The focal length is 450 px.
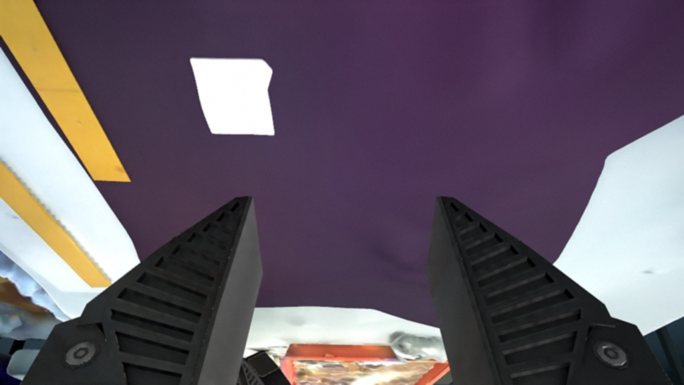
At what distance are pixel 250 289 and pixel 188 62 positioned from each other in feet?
0.544

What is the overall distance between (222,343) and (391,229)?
11.49 inches

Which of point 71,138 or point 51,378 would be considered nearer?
point 51,378

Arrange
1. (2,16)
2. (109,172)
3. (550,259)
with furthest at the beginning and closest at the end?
(550,259), (109,172), (2,16)

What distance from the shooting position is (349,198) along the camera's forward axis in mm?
344

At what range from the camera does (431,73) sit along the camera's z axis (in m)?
0.244

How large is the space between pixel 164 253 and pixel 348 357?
585mm

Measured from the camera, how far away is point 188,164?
0.310 meters

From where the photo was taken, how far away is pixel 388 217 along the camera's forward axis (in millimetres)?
361

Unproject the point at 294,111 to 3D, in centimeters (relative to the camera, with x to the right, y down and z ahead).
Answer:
(-2.8, -4.8, 26.8)

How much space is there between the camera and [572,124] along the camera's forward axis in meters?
0.262

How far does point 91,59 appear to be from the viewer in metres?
0.237

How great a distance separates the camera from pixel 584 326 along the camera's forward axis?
0.083 metres

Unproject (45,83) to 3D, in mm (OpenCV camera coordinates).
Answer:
(-162, -60, 247)

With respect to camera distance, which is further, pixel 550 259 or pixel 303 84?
pixel 550 259

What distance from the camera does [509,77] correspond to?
24.1cm

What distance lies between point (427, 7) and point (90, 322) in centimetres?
19.0
